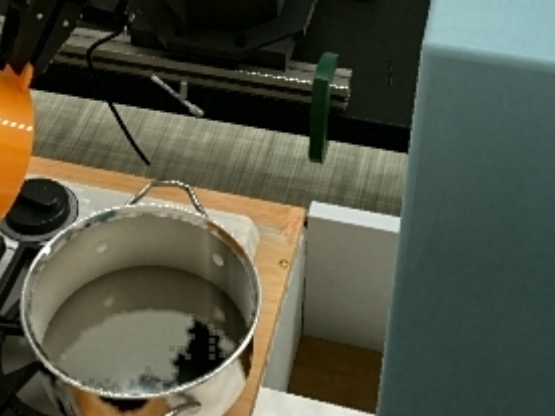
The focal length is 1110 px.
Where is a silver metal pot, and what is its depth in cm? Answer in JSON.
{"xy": [149, 356], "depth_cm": 67.4}
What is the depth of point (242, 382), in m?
0.649
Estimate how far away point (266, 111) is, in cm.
94.0
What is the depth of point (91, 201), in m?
0.810
